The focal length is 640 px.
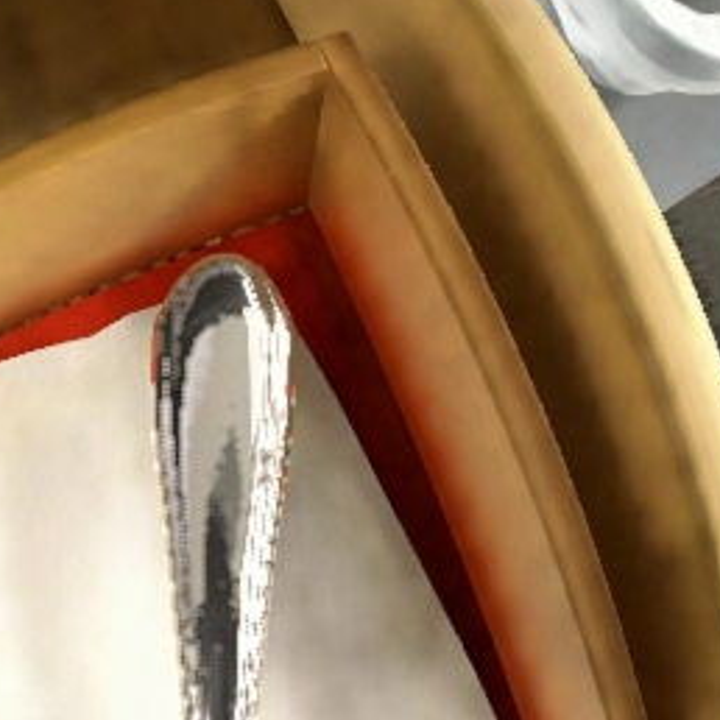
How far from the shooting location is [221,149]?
0.10 metres

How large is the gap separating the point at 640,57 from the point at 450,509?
7.64 inches

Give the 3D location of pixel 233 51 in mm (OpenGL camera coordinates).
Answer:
(-32, 85, -158)

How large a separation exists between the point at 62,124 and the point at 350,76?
9.5 centimetres

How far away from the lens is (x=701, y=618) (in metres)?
0.08

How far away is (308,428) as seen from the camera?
127 mm

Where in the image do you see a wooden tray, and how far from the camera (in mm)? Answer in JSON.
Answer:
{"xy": [489, 442], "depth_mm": 95}

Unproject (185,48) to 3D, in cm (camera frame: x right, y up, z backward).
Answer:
(-4.5, 8.6, -15.7)

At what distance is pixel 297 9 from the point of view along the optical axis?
0.15 metres

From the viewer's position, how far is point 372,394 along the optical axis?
138 millimetres

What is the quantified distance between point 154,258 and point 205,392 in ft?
0.20

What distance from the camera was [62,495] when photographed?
0.394ft

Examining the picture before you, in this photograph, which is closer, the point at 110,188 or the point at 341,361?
the point at 110,188

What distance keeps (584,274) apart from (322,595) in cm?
8.1

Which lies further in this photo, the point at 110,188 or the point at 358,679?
the point at 358,679

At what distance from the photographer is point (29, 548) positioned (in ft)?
0.38

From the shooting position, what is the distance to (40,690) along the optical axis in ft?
0.36
